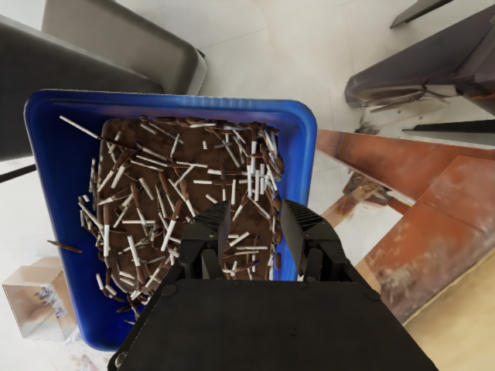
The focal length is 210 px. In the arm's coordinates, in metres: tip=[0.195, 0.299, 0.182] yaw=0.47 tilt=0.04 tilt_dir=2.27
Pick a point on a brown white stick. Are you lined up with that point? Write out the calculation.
Brown white stick: at (138, 267)
Where the gripper would land: (253, 177)
Error right in the picture ≈ -0.142 m
Error up in the picture ≈ -0.095 m
Picture right, in the arm's axes = (cos(yaw), sin(yaw)) = (cos(0.47), sin(0.47)) = (0.892, 0.453)
Picture up, in the arm's axes = (-sin(yaw), cos(yaw)) = (-0.453, 0.892)
Move = error right × picture right + error up × picture up = -0.142 × (0.892, 0.453) + (-0.095) × (-0.453, 0.892) = (-0.084, -0.149) m
Target = tip + move = (0.195, 0.299) + (-0.084, -0.149) = (0.111, 0.150) m
Distance to move = √((-0.084)² + (-0.149)²) = 0.171 m
Lined up (within 0.02 m)? 0.171 ≥ 0.02, so no
